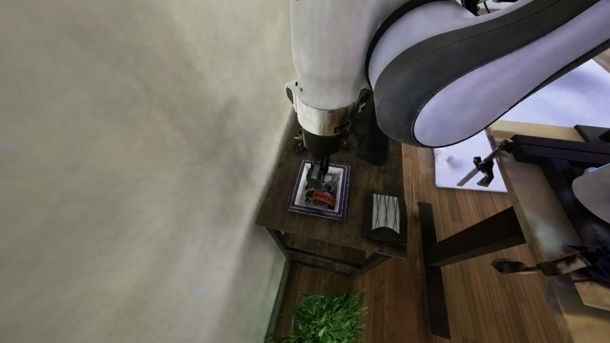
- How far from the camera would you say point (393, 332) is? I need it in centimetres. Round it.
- 93 centimetres
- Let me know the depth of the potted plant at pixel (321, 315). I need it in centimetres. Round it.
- 80 centimetres
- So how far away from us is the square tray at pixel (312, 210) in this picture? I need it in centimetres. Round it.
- 46 centimetres
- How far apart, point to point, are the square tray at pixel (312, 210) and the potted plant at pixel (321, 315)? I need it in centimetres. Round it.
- 61 centimetres
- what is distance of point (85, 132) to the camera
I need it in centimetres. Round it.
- 14 centimetres
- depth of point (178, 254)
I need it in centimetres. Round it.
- 26 centimetres
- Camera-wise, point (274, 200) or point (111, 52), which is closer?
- point (111, 52)
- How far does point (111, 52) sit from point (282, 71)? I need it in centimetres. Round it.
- 41 centimetres
